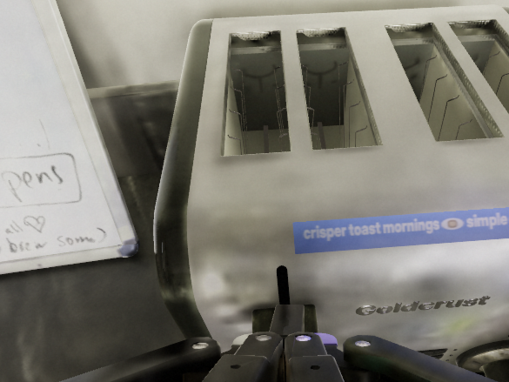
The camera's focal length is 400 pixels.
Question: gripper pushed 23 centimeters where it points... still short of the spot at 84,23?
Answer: no

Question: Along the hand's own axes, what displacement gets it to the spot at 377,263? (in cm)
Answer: right by 3.9 centimeters, up by 2.6 centimeters, forward by 1.3 centimeters

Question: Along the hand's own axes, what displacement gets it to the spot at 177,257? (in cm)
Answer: left by 5.0 centimeters, up by 3.0 centimeters, forward by 0.8 centimeters

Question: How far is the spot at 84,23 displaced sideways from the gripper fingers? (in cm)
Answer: left by 18.4 centimeters

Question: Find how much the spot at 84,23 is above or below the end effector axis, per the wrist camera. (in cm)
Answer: up by 20.0 centimeters

